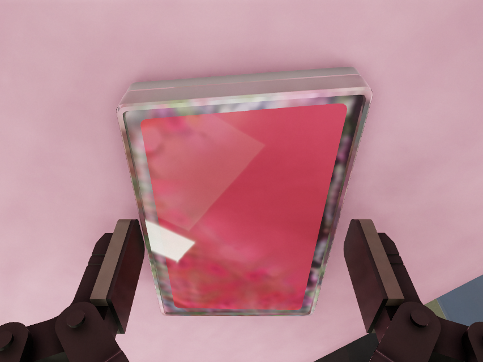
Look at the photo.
Distance from the fingertips to the red flat box @ (296, 75): 6.5 cm.
The approach depth from the fingertips to the spot at (367, 335) is about 9.3 cm.
Distance from the claw tips to the spot at (346, 72) is estimated at 7.2 cm.
The forward offset of the spot at (302, 74) from the gripper's fingertips along the approach axis is 0.6 cm.
